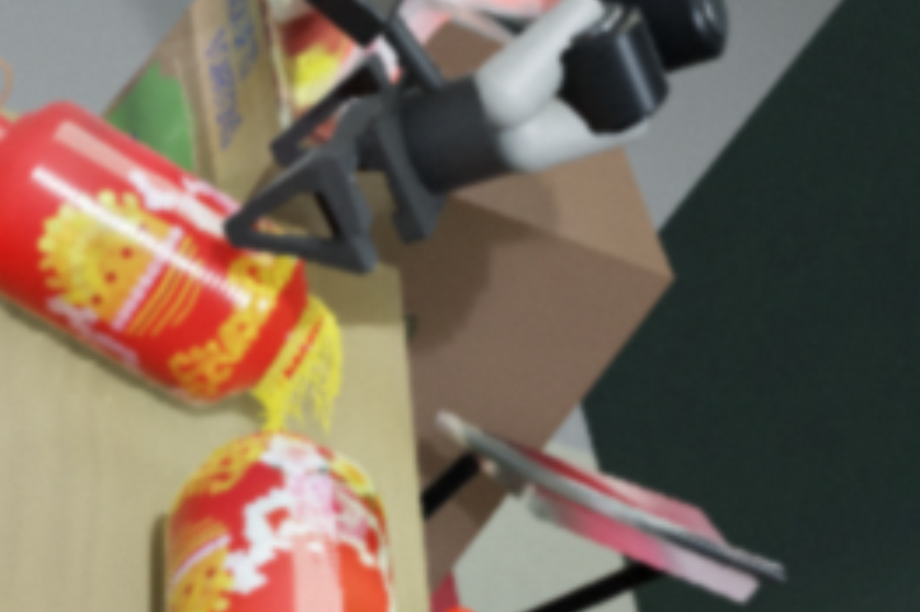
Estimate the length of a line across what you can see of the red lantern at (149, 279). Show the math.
Physical size: about 10.4 cm
Endpoints: (105, 354), (206, 185)
Apparent size = sqrt((206 - 105)^2 + (354 - 185)^2) = 197 px
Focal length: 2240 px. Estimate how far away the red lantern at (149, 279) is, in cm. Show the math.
Depth = focal length * physical size / apparent size = 2240 * 10.4 / 197 = 118.3 cm
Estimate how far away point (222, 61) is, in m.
1.54
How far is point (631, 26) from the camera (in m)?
1.15
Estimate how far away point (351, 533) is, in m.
1.07
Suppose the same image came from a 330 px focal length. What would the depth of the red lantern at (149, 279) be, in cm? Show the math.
Depth = focal length * physical size / apparent size = 330 * 10.4 / 197 = 17.4 cm
